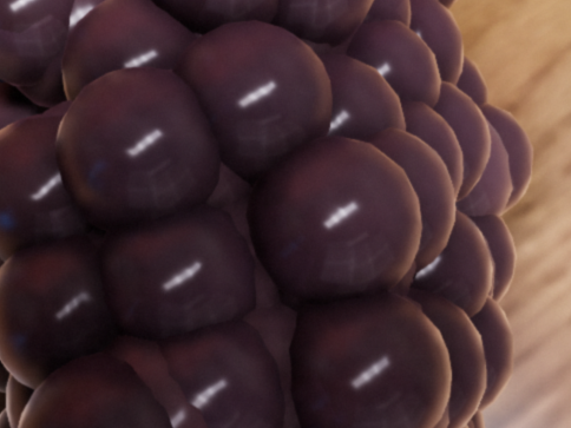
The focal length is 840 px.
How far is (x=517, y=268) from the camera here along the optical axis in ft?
0.481

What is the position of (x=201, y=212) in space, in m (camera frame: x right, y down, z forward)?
(-0.009, 0.000, 0.092)

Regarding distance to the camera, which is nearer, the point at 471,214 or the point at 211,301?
the point at 211,301

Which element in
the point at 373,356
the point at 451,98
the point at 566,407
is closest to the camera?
the point at 373,356

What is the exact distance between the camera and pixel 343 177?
8.9 centimetres

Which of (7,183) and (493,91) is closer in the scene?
(7,183)

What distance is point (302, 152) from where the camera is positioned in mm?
92

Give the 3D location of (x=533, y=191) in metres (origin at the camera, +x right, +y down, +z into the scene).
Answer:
(0.044, -0.004, 0.152)

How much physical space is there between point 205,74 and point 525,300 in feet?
0.257

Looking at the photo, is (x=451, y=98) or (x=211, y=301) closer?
(x=211, y=301)

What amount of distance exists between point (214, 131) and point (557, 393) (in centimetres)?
8.1

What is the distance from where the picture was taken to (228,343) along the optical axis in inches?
3.45

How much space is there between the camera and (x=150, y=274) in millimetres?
87

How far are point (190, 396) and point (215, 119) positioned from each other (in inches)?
1.16

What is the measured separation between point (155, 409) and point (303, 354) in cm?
1.7

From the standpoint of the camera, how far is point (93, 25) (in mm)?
99

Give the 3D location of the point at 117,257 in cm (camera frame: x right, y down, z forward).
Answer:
(-1.8, 0.5, 8.9)

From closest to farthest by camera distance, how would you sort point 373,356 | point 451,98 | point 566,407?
1. point 373,356
2. point 451,98
3. point 566,407

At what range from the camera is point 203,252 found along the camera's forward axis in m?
0.088

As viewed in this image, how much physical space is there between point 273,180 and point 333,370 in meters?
0.021

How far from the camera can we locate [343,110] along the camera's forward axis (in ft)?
0.324

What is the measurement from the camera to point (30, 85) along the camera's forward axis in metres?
0.111
